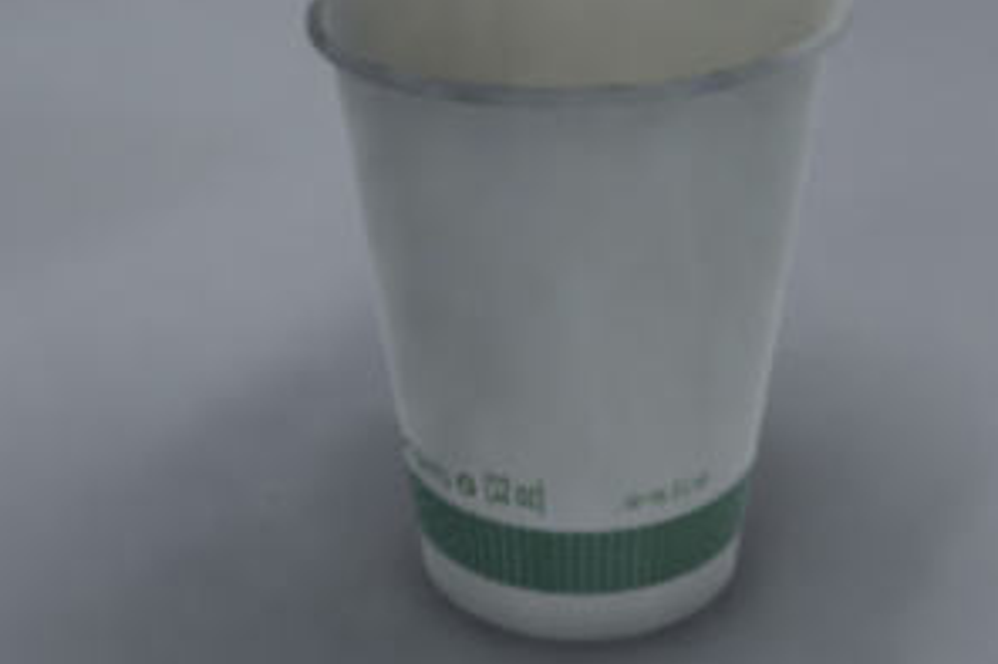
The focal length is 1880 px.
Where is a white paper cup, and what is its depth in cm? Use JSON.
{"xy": [561, 214], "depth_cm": 28.2}
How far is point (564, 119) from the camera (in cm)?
27.4
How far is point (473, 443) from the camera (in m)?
0.312
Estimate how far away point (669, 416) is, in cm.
30.5
